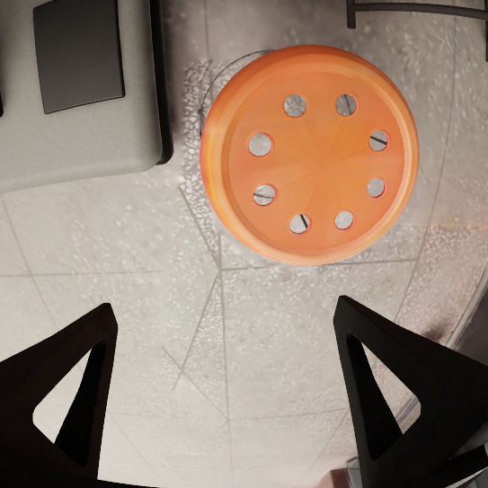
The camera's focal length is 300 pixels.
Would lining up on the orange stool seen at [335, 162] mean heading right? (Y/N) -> Y.
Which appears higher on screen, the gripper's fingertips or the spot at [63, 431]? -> The gripper's fingertips.
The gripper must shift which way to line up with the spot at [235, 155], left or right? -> Right.
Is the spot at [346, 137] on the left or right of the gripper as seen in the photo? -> Right.
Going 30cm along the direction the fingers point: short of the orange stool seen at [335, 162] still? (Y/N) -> N.
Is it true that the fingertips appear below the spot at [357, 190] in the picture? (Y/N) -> Y.
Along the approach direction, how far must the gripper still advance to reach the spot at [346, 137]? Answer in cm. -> 24.9cm.
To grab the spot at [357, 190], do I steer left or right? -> Right.
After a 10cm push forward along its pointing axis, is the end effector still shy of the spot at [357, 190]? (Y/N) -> Y.
